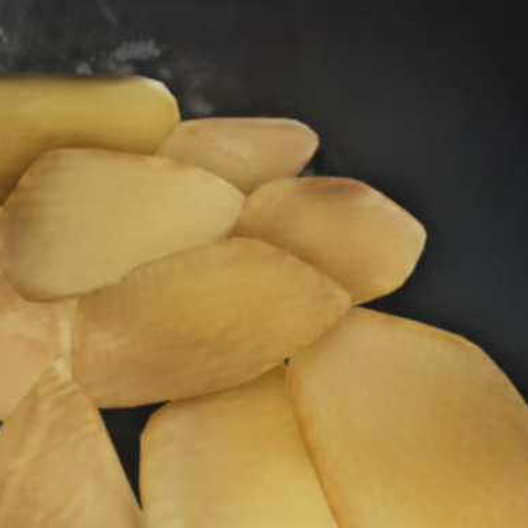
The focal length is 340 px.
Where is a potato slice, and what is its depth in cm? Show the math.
Position in the image: (146, 344)
Edge pixels: (70, 352), (337, 285)
Apparent size = sqrt((337 - 70)**2 + (352 - 285)**2) = 275 px
Real size ~ 5.9 cm
Distance from the camera = focal length * real size / apparent size = 340 * 5.9 / 275 = 7.3 cm
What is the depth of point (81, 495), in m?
0.063
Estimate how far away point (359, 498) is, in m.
0.063
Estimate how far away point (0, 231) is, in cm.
7.1
